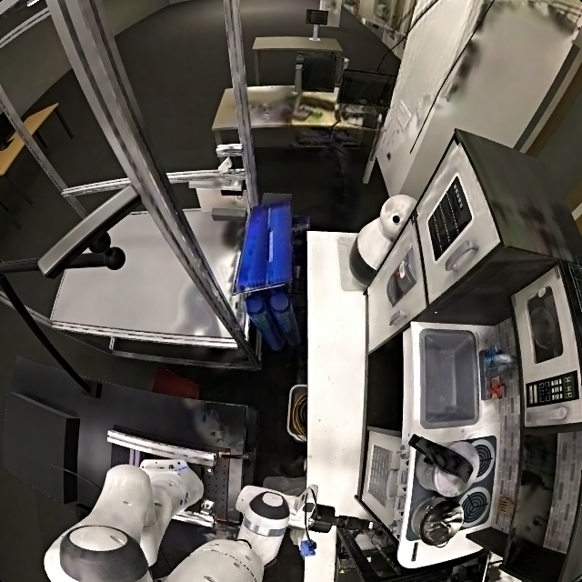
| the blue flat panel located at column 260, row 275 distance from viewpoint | 114.2 cm. |
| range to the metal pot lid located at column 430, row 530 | 40.9 cm. |
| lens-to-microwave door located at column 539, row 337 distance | 38.3 cm. |
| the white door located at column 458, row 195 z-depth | 47.7 cm. |
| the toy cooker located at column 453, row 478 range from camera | 42.8 cm. |
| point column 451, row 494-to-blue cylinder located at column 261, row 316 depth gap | 77.4 cm. |
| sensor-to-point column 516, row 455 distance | 45.9 cm. |
